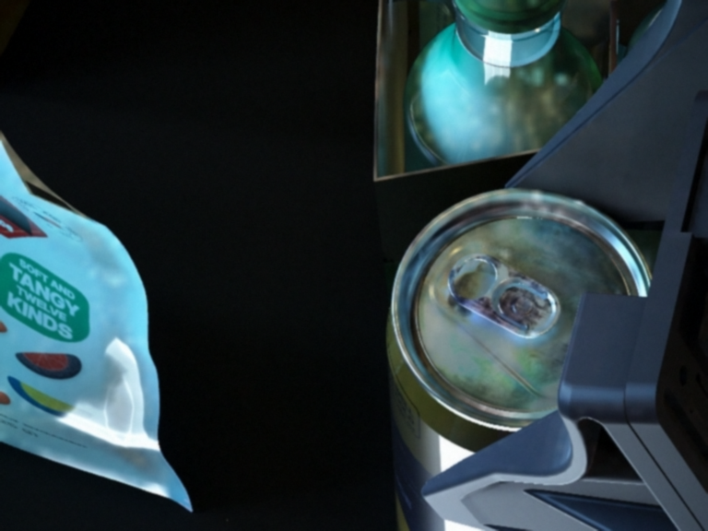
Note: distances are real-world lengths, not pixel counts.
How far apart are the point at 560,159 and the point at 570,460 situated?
10.9 centimetres

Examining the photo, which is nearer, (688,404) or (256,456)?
(688,404)

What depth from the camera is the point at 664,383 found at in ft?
1.220

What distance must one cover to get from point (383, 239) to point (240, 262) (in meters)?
0.098

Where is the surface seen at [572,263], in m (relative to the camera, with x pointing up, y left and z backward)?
(0.000, -0.045, -0.504)

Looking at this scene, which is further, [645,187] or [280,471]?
[280,471]

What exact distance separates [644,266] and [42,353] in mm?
146

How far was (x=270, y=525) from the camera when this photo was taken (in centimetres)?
63.2

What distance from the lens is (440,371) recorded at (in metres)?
0.495

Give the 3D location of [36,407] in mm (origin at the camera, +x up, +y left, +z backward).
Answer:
(-34, 76, -583)

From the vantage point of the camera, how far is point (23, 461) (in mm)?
643

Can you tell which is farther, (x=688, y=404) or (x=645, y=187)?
(x=645, y=187)

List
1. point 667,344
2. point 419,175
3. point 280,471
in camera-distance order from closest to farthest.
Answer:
point 667,344, point 419,175, point 280,471

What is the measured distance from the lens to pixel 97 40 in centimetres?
69.9

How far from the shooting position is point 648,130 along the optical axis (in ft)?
1.577

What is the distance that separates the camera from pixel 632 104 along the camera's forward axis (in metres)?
0.474

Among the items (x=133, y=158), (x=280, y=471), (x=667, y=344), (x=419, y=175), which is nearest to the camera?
(x=667, y=344)

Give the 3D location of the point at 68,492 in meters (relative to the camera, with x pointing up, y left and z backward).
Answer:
(-0.060, 0.075, -0.638)

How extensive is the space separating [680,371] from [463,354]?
0.119 m

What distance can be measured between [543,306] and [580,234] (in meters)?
0.020

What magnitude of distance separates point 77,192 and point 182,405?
7.2 centimetres

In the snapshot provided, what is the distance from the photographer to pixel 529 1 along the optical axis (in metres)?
0.514

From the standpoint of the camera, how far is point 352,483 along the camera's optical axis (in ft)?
2.089
